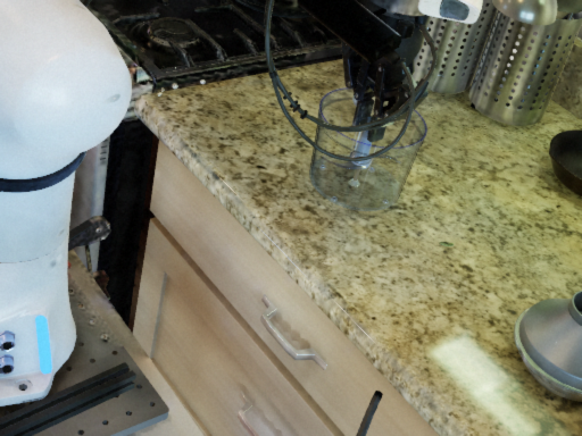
What depth would a depth sensor at the camera report for the grate at (x=165, y=80)?
1: 2.39 m 2: 8.03 m 3: 4.38 m 4: 1.31 m
Answer:
4: 1.31 m
Calculate the distance from the silver utensil holder at (x=501, y=41) to the grate at (x=165, y=80).
1: 0.34 m 2: 0.49 m 3: 0.24 m 4: 0.17 m
Answer:
2: 0.49 m
Say the depth of point (x=138, y=395).
1: 0.94 m 2: 1.46 m 3: 0.60 m 4: 0.39 m
Answer:
1: 0.94 m
closer to camera: point (x=150, y=211) or point (x=51, y=1)?
1: point (x=150, y=211) 2: point (x=51, y=1)
Answer:
2: point (x=51, y=1)
